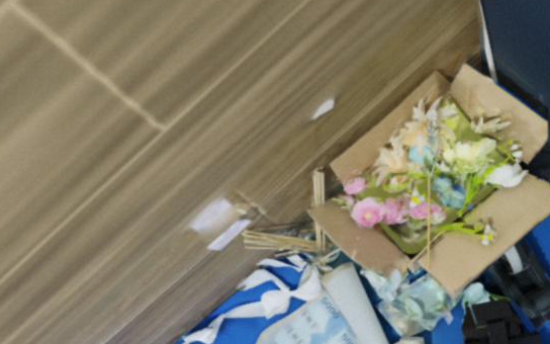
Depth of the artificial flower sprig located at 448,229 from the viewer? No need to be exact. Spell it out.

seventy-five centimetres

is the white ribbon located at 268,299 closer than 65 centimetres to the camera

no

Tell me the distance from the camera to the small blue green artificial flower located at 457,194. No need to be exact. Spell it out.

seventy-six centimetres

